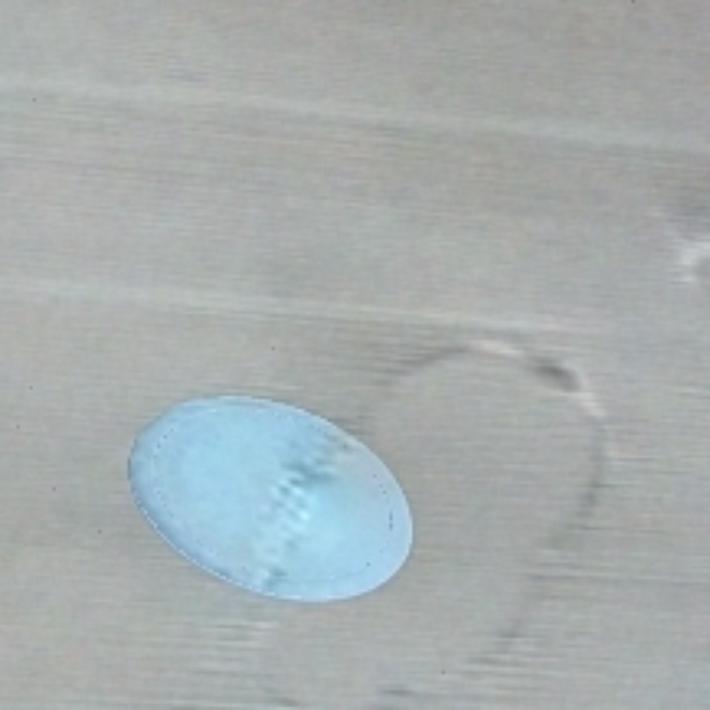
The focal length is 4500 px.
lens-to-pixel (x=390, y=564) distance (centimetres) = 117.1
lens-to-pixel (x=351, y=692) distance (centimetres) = 113.1
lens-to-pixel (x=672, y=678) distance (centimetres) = 117.2
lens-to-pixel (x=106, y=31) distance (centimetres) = 131.8
